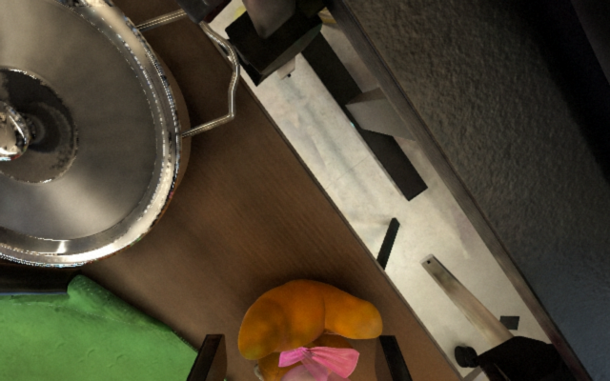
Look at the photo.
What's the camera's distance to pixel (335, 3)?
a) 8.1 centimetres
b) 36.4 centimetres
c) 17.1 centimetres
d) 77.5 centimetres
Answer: a)
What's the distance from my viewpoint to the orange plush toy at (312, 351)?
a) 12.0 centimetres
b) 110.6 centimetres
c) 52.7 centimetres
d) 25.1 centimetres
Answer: a)
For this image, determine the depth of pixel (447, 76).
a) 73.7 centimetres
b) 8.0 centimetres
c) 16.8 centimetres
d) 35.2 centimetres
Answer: b)
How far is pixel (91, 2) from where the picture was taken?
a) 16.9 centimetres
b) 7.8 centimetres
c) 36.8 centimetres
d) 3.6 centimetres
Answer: b)
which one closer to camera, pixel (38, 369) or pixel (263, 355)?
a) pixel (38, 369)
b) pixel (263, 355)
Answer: b)
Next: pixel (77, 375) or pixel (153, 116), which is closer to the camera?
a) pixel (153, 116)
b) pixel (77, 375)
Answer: a)
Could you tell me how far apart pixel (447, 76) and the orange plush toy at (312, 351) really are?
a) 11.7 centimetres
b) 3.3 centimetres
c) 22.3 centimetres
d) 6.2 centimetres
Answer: a)
